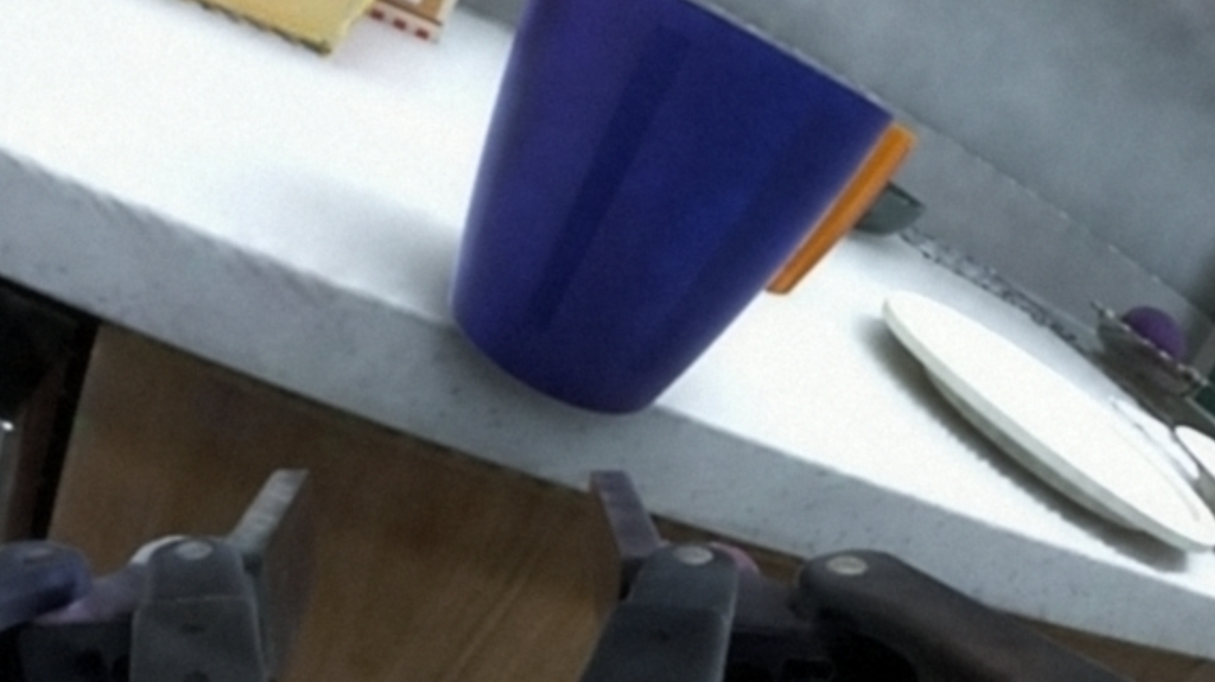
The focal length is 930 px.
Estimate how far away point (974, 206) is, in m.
0.890
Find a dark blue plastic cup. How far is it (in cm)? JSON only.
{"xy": [709, 174], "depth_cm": 15.1}
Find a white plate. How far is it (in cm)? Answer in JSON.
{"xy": [1100, 462], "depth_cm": 35.2}
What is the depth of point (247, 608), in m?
0.084
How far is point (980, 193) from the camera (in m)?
0.884
